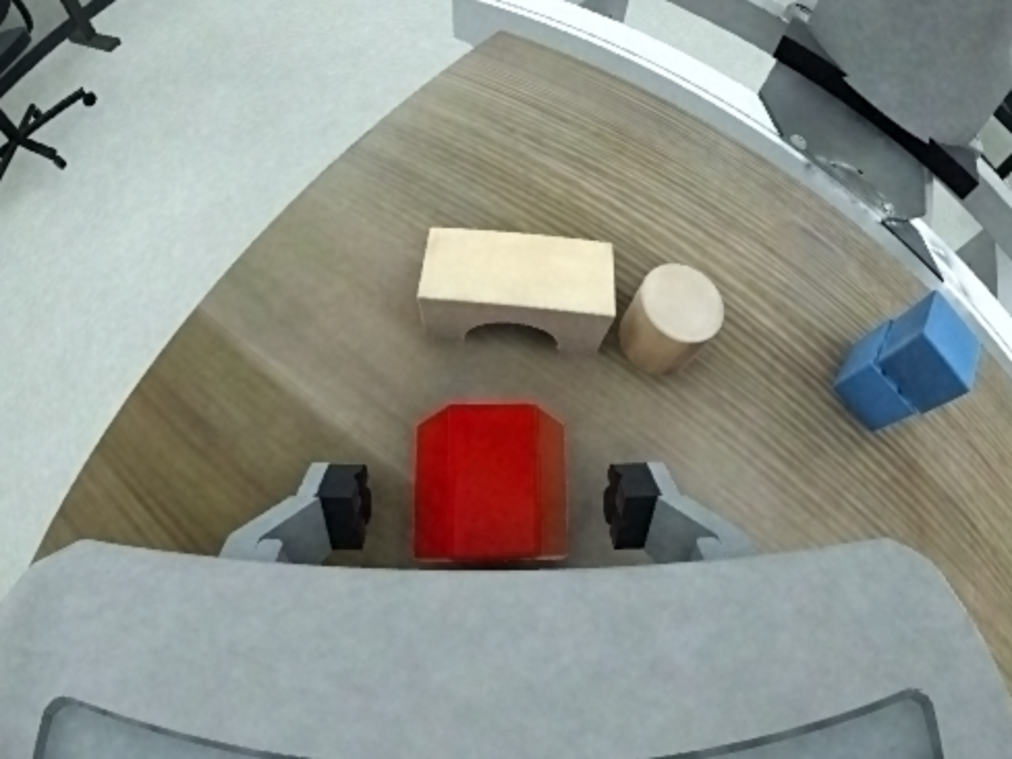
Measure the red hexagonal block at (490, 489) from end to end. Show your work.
True size ≈ 3.9 cm
Edge pixels: (490, 402), (490, 559)
Size in pixels = 559 − 402 = 157 px
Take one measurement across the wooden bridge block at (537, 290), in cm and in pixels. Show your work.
True size ≈ 6.0 cm
Edge pixels: (421, 278), (615, 299)
Size in pixels = √((615 − 421)² + (299 − 278)²) = 195 px
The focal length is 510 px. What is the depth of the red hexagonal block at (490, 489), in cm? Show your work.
Depth = focal length × true size / size in pixels = 510 × 3.9 / 157 = 12.7 cm
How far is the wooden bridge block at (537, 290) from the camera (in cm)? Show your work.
Depth = focal length × true size / size in pixels = 510 × 6.0 / 195 = 15.7 cm
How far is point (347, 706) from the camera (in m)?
0.06
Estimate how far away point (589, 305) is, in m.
0.15
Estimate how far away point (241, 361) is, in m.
0.17
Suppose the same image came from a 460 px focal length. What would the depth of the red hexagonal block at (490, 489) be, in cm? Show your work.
Depth = focal length × true size / size in pixels = 460 × 3.9 / 157 = 11.4 cm
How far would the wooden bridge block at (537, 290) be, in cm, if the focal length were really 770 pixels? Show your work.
Depth = focal length × true size / size in pixels = 770 × 6.0 / 195 = 23.7 cm
